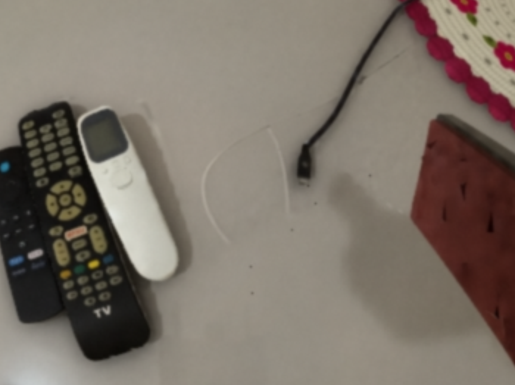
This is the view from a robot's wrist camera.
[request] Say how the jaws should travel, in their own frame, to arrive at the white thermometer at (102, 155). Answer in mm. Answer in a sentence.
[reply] The fingertips will meet the white thermometer at (102, 155) after a gripper-frame move of 70 mm to the left, 93 mm down and 220 mm forward.
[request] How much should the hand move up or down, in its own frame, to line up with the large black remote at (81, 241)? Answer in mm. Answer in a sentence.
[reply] Shift 145 mm down to line up.
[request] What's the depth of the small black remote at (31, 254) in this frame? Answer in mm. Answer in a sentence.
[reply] The camera is 299 mm from the small black remote at (31, 254).
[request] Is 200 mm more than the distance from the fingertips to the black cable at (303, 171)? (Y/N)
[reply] N
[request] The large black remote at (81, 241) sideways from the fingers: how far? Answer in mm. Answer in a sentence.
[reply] That's 83 mm to the left.
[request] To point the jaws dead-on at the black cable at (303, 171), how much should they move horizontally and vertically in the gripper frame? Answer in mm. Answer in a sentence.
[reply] To center the black cable at (303, 171) on the tool axis, the gripper moves 82 mm to the right and 111 mm down.
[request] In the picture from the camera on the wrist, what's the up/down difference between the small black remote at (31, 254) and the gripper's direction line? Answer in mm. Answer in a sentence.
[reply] Move 156 mm down.
